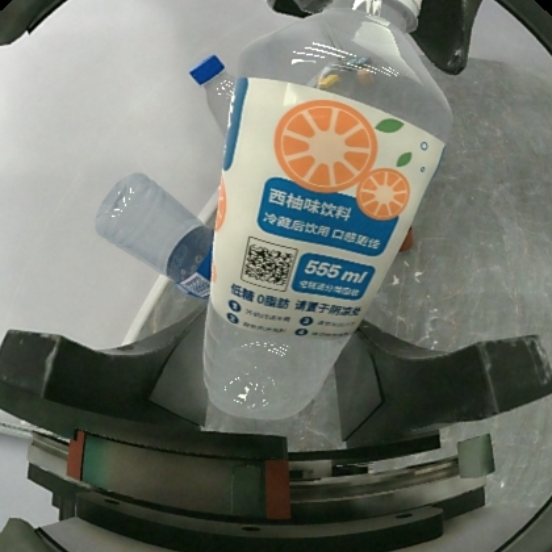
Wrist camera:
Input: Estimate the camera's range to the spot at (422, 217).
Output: approx. 27 cm
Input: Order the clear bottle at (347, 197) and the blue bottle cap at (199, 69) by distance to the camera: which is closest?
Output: the clear bottle
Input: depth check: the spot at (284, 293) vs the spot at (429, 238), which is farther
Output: the spot at (429, 238)
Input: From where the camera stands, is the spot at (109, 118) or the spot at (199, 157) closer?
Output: the spot at (109, 118)
